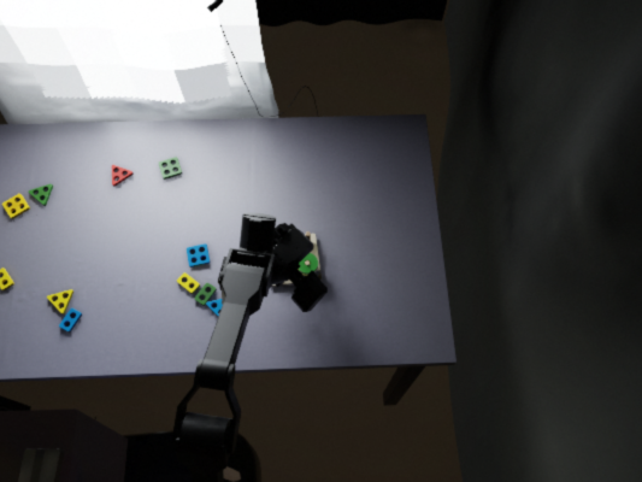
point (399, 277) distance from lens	4 ft
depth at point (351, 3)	8 ft
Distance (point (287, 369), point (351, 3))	6 ft
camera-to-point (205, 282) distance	4 ft
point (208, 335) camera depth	4 ft
